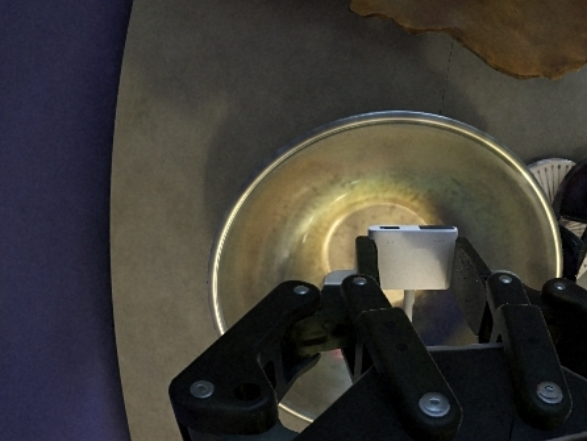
proximity winner the spot at pixel column 83, row 107 vs the white dongle at pixel column 403, row 257 - the white dongle at pixel column 403, row 257
the spot at pixel column 32, row 141 depth (from camera) - 19.2 cm
the spot at pixel column 215, row 65 distance to camera - 24.6 cm
Euclidean distance the spot at pixel column 32, row 141 to the white dongle at pixel column 403, row 257 - 20.6 cm
deeper object, the spot at pixel column 223, row 8 vs the spot at pixel column 419, row 0 - the spot at pixel column 223, row 8
nearest pick (the spot at pixel column 503, row 51, the spot at pixel column 328, row 55) - the spot at pixel column 503, row 51
